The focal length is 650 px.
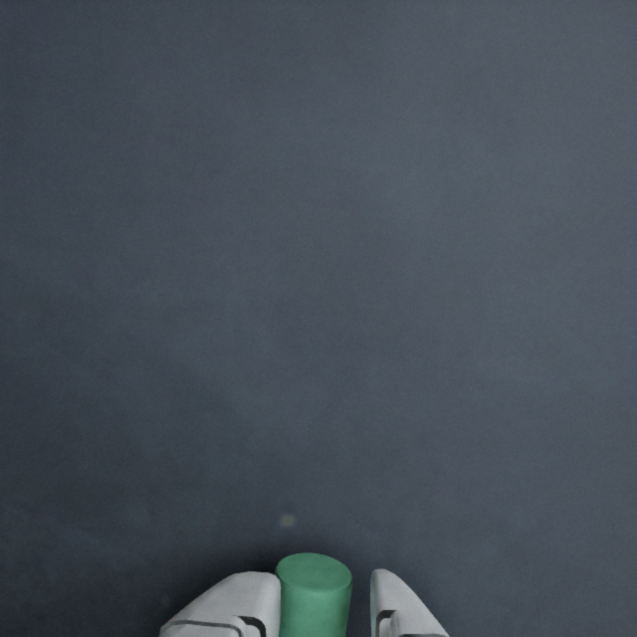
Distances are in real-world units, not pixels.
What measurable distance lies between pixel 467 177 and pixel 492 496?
0.044 meters

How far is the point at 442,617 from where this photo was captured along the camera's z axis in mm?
94

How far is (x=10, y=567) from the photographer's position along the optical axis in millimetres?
92

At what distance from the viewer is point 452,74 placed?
3.37 inches

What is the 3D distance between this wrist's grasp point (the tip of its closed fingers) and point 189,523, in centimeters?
1.5

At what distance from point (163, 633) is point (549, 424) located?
0.057 meters

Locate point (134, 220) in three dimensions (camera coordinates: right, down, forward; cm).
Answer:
(-2.4, -1.3, 8.7)

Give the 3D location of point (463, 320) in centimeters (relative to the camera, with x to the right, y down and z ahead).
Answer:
(2.0, 0.0, 8.9)

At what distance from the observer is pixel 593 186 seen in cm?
8.7

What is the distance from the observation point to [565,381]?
0.296 feet

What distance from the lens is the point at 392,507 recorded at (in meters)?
0.092

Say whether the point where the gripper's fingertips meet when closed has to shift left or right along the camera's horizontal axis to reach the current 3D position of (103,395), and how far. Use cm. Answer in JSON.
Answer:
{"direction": "left", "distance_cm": 2.0}

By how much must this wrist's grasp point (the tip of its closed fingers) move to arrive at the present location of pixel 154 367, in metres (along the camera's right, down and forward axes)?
(-0.013, -0.025, 0.010)

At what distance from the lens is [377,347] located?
8.9 centimetres

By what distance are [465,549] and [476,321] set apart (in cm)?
3.3

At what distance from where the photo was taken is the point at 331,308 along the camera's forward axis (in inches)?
3.49

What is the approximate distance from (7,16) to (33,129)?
14mm

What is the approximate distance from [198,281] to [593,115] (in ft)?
0.186

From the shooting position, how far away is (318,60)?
3.35 inches

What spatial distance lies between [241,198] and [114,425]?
0.036 m

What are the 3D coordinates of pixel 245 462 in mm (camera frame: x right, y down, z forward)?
(-10, 20, 91)
